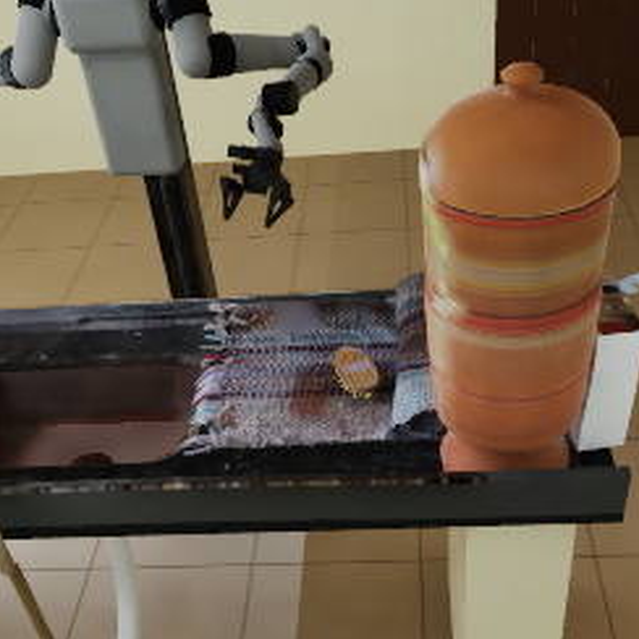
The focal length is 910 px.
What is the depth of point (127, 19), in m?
1.797
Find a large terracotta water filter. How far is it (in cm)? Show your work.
Pixel: (546, 302)
Opposite edges: (426, 323), (597, 325)
Size in the image = sqrt((597 - 426)^2 + (325 - 323)^2) = 171 px
True size: about 21.5 cm
Distance = focal length * true size / size in the image = 910 * 21.5 / 171 = 114.4 cm
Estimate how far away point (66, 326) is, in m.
1.779
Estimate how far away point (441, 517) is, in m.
1.315
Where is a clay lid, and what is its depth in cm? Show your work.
Pixel: (517, 124)
Opposite edges: (424, 140), (620, 140)
Size in the image = 620 - 424 = 196 px
True size: about 22.0 cm
Distance = focal length * true size / size in the image = 910 * 22.0 / 196 = 102.1 cm
